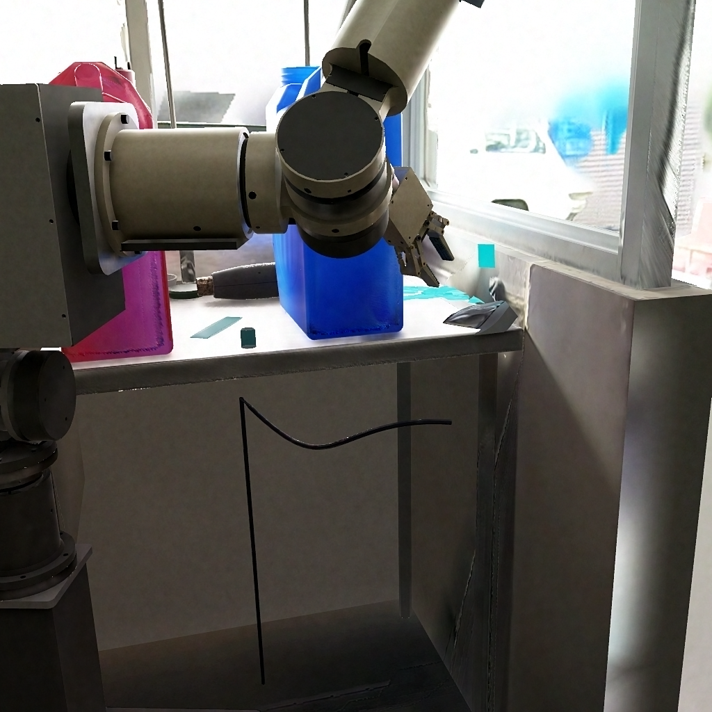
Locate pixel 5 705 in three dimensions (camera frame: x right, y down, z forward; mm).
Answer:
(-444, 442, 1029)

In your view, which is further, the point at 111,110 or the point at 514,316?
the point at 514,316

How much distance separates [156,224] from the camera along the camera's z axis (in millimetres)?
854

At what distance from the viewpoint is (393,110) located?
85.2 cm

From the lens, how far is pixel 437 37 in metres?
0.839

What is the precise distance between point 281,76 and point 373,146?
2.246ft

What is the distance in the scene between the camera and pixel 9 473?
943 millimetres

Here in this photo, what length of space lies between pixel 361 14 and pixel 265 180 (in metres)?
0.189

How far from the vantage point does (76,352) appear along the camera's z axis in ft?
3.913

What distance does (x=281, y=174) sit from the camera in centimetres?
86.8

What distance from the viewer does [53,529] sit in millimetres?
1019

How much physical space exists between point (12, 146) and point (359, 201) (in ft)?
1.131

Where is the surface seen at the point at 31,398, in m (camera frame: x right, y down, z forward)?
(-0.365, 0.047, 0.915)

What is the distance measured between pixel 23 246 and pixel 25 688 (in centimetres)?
56.8

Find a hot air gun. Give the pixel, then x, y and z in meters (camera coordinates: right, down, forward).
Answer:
(249, 284), at (-0.204, -0.137, 1.557)

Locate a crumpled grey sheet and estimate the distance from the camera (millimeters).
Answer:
(496,318), 1323 millimeters

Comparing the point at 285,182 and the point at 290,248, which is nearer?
the point at 285,182

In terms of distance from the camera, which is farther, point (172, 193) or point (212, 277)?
point (212, 277)

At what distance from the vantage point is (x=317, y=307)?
1.271 meters
